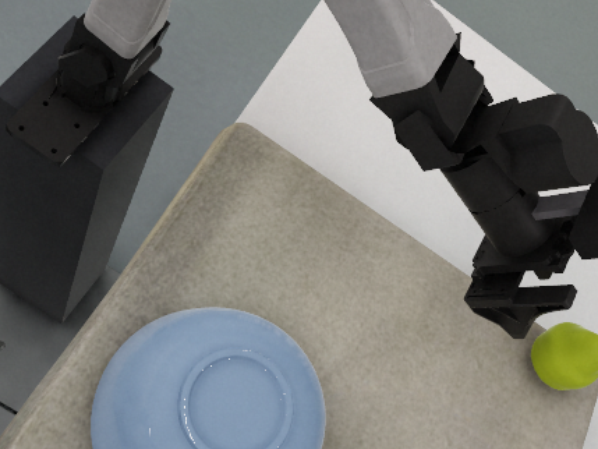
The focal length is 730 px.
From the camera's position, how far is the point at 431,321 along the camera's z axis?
74.6cm

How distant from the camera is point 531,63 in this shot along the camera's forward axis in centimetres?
215.4

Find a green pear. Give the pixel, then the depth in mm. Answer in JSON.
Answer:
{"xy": [580, 361], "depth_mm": 717}

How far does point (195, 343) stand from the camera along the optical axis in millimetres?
570

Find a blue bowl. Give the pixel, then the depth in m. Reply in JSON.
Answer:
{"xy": [208, 386], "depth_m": 0.557}

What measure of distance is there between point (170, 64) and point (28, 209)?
2.564 feet

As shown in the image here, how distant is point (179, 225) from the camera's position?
27.08 inches

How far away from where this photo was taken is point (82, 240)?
100.5 centimetres

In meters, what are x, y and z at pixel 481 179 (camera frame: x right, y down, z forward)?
(0.148, -0.036, 0.594)

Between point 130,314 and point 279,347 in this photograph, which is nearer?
point 279,347

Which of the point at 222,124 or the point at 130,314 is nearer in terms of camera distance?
the point at 130,314

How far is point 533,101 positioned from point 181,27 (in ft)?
4.391

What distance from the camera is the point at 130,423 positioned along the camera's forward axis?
21.40 inches

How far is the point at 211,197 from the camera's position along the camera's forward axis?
0.710 metres

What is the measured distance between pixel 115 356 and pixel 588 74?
6.548ft

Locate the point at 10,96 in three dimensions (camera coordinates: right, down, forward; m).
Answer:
(-0.311, -0.137, 0.807)

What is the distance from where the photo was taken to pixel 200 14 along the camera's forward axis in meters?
1.796

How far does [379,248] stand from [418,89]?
0.246 meters

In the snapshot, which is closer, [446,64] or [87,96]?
[446,64]
